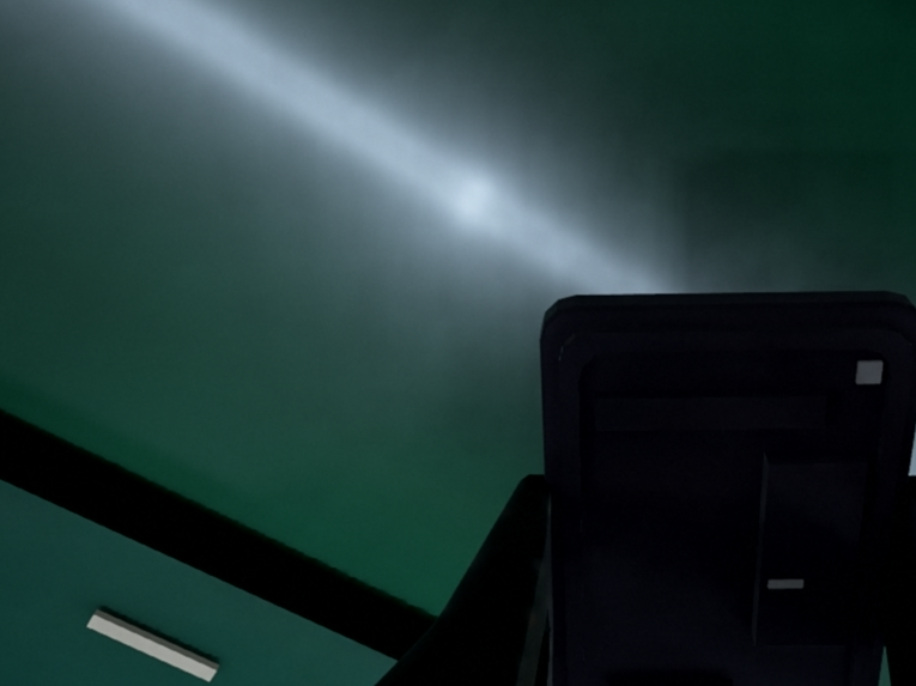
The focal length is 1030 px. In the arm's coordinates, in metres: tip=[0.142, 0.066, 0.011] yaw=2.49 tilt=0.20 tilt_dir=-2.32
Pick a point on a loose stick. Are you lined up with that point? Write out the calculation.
Loose stick: pixel (149, 644)
Where the gripper would land: (680, 360)
Error right in the picture ≈ -0.083 m
Error up in the picture ≈ -0.042 m
Picture right, in the arm's axes = (cos(yaw), sin(yaw)) = (cos(2.49), sin(2.49)) = (-0.795, 0.606)
Picture up, in the arm's axes = (-sin(yaw), cos(yaw)) = (-0.606, -0.795)
Move = error right × picture right + error up × picture up = -0.083 × (-0.795, 0.606) + (-0.042) × (-0.606, -0.795) = (0.091, -0.017) m
New position = tip + move = (0.142, 0.066) + (0.091, -0.017) = (0.233, 0.049) m
Distance to move = √(0.091² + (-0.017)²) = 0.093 m
Lined up (within 0.02 m)? 0.093 ≥ 0.02, so no
